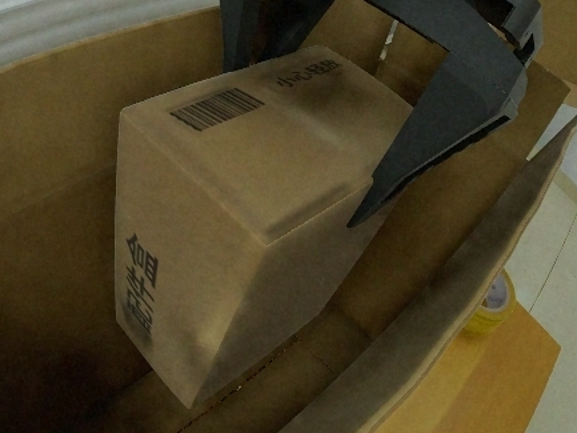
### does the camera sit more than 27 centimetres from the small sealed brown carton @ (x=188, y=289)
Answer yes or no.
no

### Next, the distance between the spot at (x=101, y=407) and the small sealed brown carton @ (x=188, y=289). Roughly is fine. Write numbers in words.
twenty-six centimetres

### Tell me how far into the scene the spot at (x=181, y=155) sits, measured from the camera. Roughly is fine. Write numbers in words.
thirteen centimetres

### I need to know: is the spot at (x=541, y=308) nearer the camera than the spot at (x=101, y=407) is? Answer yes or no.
no

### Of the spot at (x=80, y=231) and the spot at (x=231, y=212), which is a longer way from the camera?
the spot at (x=80, y=231)

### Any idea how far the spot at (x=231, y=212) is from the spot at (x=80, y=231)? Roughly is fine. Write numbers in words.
ten centimetres

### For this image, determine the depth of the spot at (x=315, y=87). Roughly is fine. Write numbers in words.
eighteen centimetres

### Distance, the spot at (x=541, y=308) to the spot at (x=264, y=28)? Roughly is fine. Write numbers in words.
one hundred fifty-five centimetres

